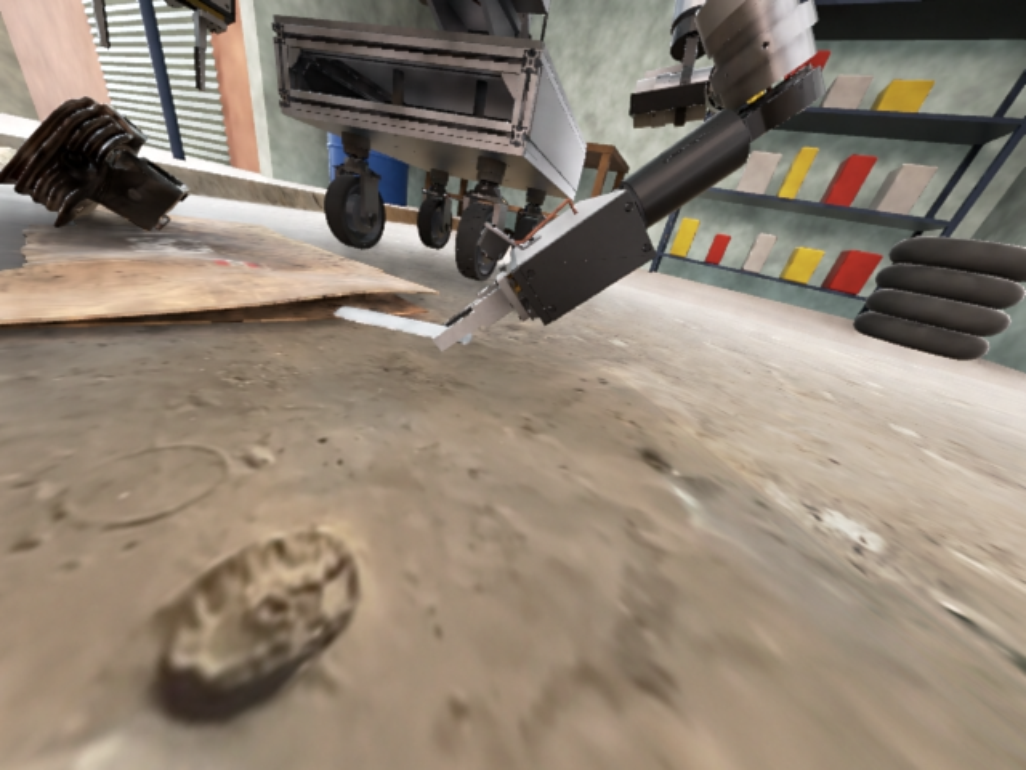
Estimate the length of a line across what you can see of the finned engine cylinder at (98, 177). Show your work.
Real size ≈ 19.0 cm
Edge pixels: (59, 227), (138, 128)
Size in the image = √((138 − 59)² + (227 − 128)²) = 127 px
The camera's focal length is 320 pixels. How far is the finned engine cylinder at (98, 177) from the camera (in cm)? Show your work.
Depth = focal length × real size ÷ size in the image = 320 × 19.0 ÷ 127 = 47.9 cm
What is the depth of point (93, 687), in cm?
9.7
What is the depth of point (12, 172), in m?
0.432
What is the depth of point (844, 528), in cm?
21.3
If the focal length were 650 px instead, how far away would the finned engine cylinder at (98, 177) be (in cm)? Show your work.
Depth = focal length × real size ÷ size in the image = 650 × 19.0 ÷ 127 = 97.2 cm
